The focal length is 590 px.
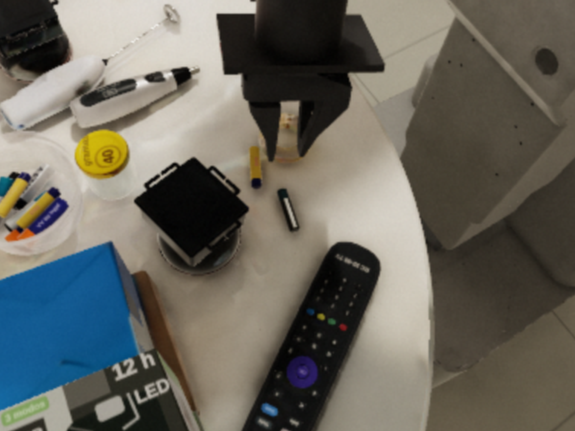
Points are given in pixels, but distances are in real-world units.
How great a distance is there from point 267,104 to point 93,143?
0.598ft

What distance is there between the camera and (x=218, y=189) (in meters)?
0.46

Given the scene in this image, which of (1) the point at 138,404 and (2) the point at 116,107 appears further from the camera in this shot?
(2) the point at 116,107

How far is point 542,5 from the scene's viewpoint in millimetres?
475

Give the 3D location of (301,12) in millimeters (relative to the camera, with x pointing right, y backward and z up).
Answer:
(8, -336, 118)

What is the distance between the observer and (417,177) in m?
0.93

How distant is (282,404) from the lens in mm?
441

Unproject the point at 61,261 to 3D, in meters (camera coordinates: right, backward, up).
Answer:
(-0.146, -0.386, -0.029)

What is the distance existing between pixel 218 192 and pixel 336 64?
0.15 metres

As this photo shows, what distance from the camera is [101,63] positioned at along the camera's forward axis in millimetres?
555

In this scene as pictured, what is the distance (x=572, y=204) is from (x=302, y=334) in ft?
2.11

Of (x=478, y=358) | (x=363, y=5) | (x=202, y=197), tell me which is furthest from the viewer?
(x=363, y=5)

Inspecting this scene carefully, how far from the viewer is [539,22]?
0.49 metres

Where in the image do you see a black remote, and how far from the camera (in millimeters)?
(296, 415), 438 millimeters

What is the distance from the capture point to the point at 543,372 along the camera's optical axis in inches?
47.21

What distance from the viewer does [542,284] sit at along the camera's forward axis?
3.342ft

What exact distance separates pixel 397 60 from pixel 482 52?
35.07 inches

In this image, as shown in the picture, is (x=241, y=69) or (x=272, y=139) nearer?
(x=241, y=69)

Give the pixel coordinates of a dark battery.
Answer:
(285, 207)
